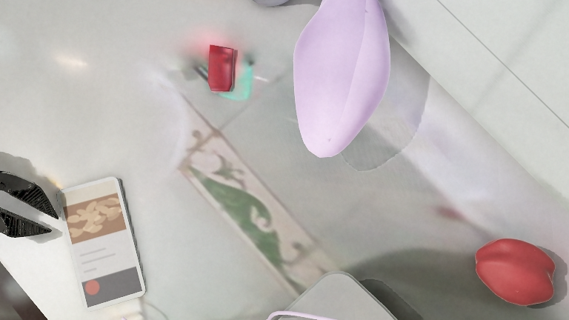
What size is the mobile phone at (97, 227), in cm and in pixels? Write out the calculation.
Physical size ≈ 16.3 cm
Edges: (86, 182), (116, 303)
Apparent size = √((116 − 86)² + (303 − 182)²) = 125 px
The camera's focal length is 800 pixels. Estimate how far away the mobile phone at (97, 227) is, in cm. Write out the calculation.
Depth = focal length × physical size ÷ apparent size = 800 × 16.3 ÷ 125 = 104.3 cm
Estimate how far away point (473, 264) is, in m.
1.017
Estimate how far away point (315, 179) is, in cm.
104.5
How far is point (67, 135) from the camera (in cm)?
107.1
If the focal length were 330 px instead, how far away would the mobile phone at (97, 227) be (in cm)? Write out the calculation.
Depth = focal length × physical size ÷ apparent size = 330 × 16.3 ÷ 125 = 43.0 cm
